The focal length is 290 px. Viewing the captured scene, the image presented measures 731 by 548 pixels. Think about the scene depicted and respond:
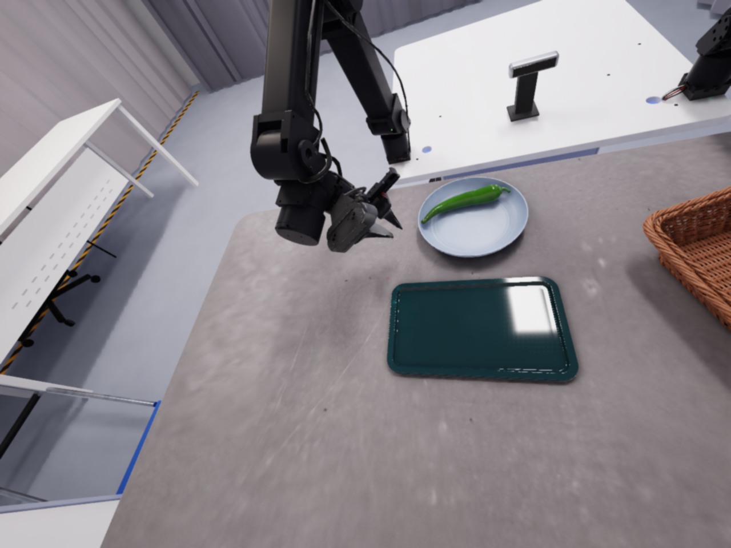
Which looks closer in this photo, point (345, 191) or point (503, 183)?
point (345, 191)

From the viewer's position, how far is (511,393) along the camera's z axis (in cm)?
40.7

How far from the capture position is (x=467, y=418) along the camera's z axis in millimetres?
407

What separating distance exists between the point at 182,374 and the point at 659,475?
759 millimetres

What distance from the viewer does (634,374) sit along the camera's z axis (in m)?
0.376

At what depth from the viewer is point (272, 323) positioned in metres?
0.596

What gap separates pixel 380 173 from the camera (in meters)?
1.913

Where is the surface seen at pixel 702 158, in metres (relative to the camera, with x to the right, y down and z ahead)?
(0.580, -0.198, 0.499)

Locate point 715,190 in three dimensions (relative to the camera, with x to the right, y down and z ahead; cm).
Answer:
(56.2, -13.4, 46.5)

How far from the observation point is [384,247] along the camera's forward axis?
0.610 m

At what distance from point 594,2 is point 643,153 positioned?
659mm

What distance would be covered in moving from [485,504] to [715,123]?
778 millimetres

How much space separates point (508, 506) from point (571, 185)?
0.538 meters

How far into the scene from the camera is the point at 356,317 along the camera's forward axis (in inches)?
21.44

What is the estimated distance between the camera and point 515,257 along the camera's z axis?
51.0 centimetres

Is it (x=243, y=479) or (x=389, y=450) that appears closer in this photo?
(x=389, y=450)

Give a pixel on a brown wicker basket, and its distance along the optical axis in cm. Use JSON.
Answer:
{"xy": [718, 305], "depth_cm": 33.8}

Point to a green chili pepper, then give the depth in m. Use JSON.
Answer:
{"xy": [495, 192], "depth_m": 0.554}

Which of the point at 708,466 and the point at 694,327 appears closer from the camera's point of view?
the point at 708,466

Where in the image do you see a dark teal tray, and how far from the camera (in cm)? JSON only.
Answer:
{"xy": [474, 345], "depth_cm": 45.1}
